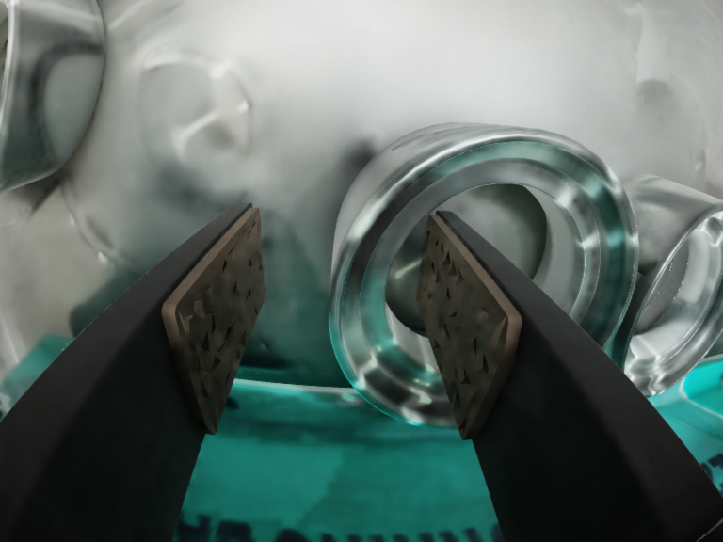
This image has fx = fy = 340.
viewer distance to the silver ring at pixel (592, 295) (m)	0.07
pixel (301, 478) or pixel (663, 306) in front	pixel (301, 478)
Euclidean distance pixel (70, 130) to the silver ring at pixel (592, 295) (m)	0.15
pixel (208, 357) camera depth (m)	0.05
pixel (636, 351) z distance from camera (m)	0.09
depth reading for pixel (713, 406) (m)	0.10
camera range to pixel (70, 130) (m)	0.07
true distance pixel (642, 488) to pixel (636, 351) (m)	0.11
